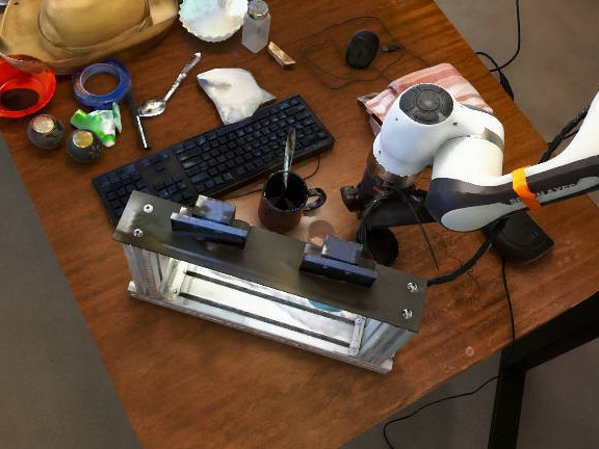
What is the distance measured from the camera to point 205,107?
4.181 feet

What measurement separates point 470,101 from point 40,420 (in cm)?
141.1

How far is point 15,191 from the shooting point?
2.008 m

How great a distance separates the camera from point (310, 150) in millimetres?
1229

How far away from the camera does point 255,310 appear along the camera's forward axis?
3.524 feet

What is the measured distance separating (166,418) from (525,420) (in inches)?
50.85

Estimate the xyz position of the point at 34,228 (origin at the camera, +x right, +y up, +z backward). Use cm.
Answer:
(-83.7, -1.1, -196.6)

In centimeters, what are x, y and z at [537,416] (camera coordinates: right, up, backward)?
(71.6, -57.8, -191.9)

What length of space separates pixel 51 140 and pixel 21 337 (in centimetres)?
90.5

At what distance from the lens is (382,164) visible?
95.6 centimetres

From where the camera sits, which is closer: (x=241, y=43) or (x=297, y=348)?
(x=297, y=348)

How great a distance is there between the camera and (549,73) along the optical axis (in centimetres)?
248.1

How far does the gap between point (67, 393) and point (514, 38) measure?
2.091 metres

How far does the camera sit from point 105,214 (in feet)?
3.770

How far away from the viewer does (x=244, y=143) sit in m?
1.229

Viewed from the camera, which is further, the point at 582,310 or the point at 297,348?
the point at 582,310

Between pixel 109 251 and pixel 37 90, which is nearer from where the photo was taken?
pixel 109 251
